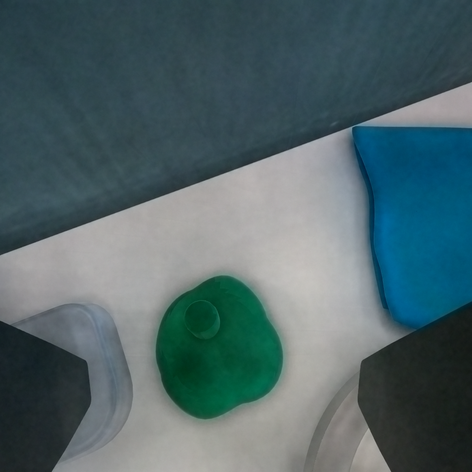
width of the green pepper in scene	45 millimeters
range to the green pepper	133 millimeters
